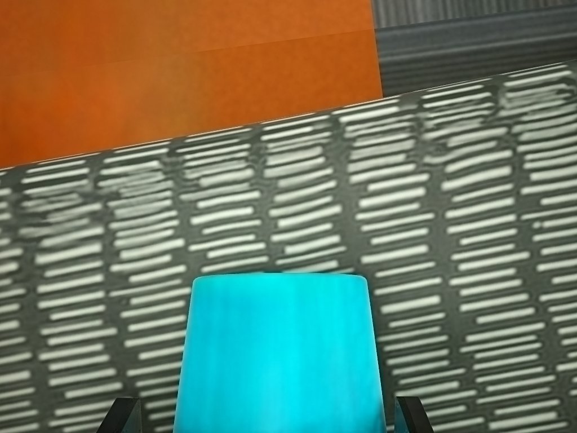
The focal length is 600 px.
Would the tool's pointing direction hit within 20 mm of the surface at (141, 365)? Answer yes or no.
no
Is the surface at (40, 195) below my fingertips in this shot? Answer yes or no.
no
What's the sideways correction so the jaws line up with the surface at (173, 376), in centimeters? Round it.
4 cm to the left
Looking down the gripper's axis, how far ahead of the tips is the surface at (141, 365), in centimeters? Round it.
3 cm
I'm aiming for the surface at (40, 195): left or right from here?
left
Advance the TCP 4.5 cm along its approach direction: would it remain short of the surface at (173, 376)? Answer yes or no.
no
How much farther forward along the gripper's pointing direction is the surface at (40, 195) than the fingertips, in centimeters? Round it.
5 cm
